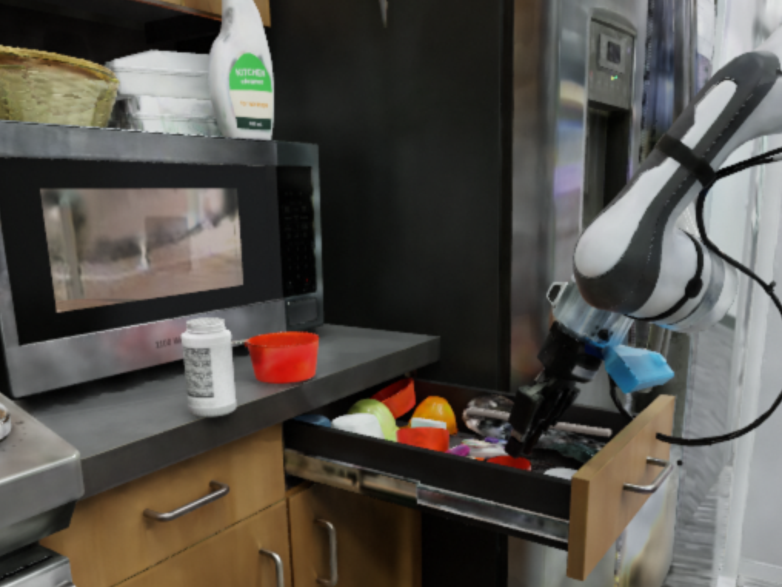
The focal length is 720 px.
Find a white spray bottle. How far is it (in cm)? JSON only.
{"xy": [245, 107], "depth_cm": 106.5}
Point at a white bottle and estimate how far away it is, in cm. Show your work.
Position in the image: (200, 373)
Opposite edges: (204, 317), (213, 417)
Size in the image = √((213 - 204)² + (417 - 317)²) = 100 px
True size ≈ 10.9 cm
Distance from the camera = focal length · true size / size in the image = 720 · 10.9 / 100 = 78.5 cm
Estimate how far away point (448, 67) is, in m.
1.078
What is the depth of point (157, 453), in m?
0.750
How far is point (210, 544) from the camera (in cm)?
87.5
